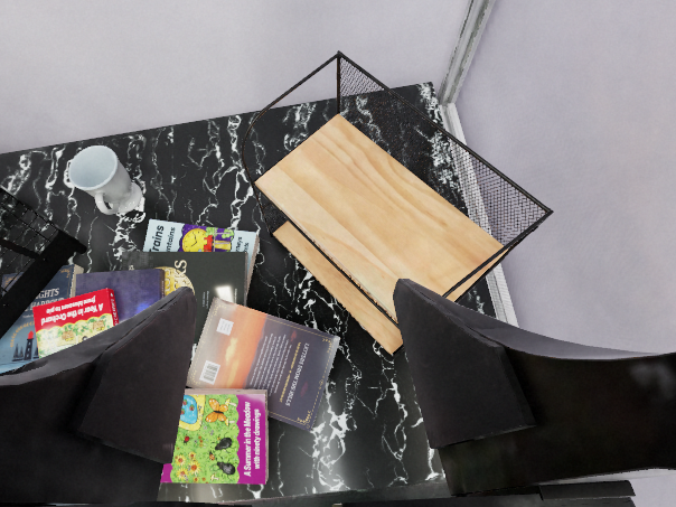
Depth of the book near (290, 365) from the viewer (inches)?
Around 20.6 in.

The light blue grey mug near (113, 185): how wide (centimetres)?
I'd say 7.4 cm.

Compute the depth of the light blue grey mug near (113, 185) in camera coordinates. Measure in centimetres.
That's 59.0 cm.

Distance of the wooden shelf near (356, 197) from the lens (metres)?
Close to 0.438 m.

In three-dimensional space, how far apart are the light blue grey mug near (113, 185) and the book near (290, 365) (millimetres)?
That's roughly 429 mm.

